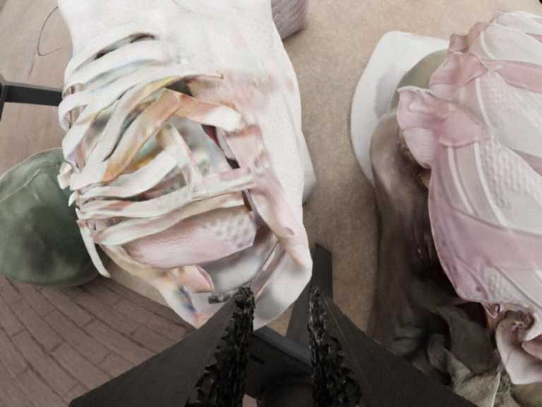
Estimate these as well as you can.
Check whether the end effector's approach axis comes within 0.03 metres of pixel <216, 142>.
A) No
B) Yes
A
Check whether the end effector's approach axis comes within 0.028 metres of pixel <271, 282>.
A) Yes
B) No
A
move needed by the fingertips to reach pixel <274, 386>, gripper frame
A) left 0.002 metres / up 0.133 metres / forward 0.025 metres
B) left 0.002 metres / down 0.133 metres / forward 0.025 metres
B
